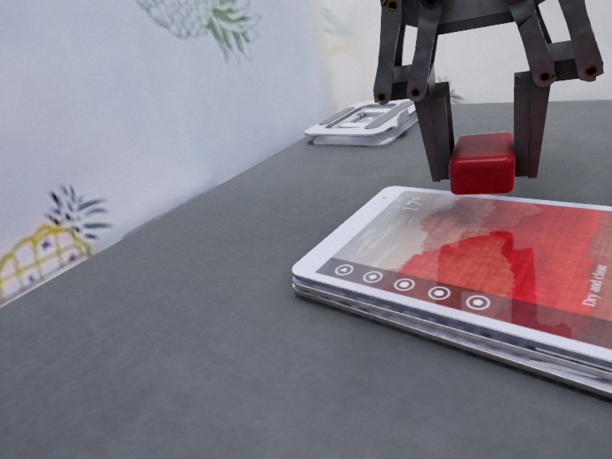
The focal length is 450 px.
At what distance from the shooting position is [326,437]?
19.5 centimetres

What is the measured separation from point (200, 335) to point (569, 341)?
197 mm

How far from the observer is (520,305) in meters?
0.213

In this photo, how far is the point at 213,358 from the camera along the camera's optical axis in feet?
0.838

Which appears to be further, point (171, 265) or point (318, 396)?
point (171, 265)

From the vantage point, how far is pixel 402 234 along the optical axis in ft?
0.961

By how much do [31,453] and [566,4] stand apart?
1.072 ft

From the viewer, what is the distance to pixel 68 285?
37.0 centimetres

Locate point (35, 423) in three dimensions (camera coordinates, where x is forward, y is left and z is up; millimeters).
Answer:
(238, 144, -103)

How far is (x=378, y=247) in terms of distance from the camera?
285mm

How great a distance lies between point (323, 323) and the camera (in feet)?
0.862

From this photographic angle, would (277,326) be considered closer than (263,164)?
Yes

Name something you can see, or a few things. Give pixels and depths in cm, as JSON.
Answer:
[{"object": "white folded tablet stand", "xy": [376, 131], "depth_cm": 51.2}, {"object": "red plug charger", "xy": [494, 174], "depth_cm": 25.4}]

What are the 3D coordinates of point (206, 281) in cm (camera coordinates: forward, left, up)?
(33.1, 7.3, -3.9)

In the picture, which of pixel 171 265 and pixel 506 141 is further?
pixel 171 265

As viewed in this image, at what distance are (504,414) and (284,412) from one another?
0.096m

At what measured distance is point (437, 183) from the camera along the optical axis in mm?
398
